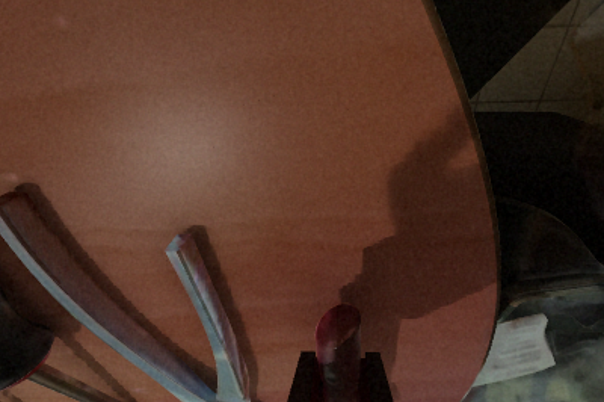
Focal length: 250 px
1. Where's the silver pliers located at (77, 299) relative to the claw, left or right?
Relative to the gripper, the silver pliers are on the left.
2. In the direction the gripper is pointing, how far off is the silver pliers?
Counting only the direction the gripper points, the silver pliers are ahead of the jaw tips by 0.8 centimetres.
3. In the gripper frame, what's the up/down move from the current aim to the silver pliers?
In end-effector coordinates, the vertical delta from the gripper's pointing axis to the silver pliers is 2.7 centimetres up.
